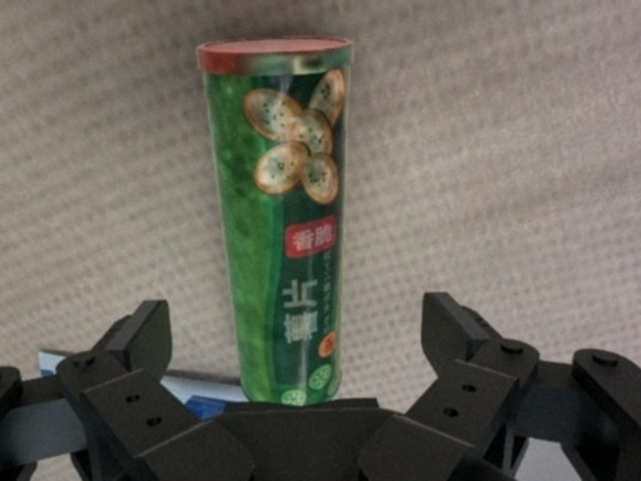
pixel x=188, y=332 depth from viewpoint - 32.1 centimeters
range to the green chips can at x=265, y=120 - 18.5 centimeters
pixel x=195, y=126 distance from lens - 25.1 centimeters
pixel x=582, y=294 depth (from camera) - 33.0 centimeters
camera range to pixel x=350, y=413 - 8.6 centimeters
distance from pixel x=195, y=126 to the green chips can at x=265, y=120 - 8.3 centimeters
